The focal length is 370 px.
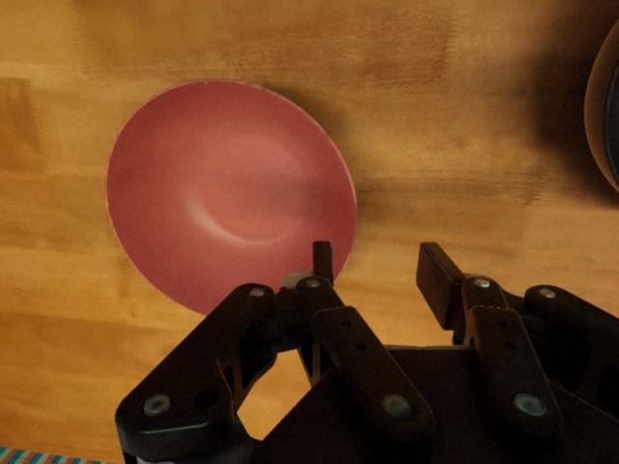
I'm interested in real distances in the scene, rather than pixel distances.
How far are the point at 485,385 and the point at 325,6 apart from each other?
0.821ft

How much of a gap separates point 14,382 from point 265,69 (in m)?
0.460

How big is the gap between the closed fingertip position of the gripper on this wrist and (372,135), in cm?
13.7

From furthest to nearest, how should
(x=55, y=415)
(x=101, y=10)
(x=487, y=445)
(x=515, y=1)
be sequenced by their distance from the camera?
1. (x=55, y=415)
2. (x=101, y=10)
3. (x=515, y=1)
4. (x=487, y=445)

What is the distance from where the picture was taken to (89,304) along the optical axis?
0.376m

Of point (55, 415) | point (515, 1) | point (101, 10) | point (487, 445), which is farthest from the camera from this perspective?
point (55, 415)

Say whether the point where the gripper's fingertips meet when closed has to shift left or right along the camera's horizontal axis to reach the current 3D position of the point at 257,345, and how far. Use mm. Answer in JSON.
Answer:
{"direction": "left", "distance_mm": 45}

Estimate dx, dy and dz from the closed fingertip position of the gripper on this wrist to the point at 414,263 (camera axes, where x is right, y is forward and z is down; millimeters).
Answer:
(59, 143, 14)

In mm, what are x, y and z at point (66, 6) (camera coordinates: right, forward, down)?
(-175, 269, -163)

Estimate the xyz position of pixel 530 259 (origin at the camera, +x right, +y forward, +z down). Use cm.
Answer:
(17.7, 30.0, 2.2)

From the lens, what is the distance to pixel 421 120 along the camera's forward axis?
0.884 feet

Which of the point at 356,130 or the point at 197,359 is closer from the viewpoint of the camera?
the point at 197,359

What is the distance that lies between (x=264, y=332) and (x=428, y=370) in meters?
0.051

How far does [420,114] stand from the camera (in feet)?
0.879

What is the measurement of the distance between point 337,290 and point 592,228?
20.4 cm

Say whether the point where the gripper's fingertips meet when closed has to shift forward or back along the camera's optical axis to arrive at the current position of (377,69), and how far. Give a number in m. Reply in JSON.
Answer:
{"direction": "forward", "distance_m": 0.088}

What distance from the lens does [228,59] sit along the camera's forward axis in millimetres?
269

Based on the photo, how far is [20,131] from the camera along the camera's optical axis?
312mm

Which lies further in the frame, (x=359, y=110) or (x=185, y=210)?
(x=185, y=210)

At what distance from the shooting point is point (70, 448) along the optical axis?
0.473 metres

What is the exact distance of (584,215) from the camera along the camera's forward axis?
281mm

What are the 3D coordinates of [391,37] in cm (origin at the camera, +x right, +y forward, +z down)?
(5.5, 25.1, -13.1)

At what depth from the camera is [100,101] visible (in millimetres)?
293

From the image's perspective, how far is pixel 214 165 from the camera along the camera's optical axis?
29.9cm

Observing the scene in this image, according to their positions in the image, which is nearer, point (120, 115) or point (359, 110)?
point (359, 110)

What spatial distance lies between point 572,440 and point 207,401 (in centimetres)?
7.3

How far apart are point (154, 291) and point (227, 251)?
97mm
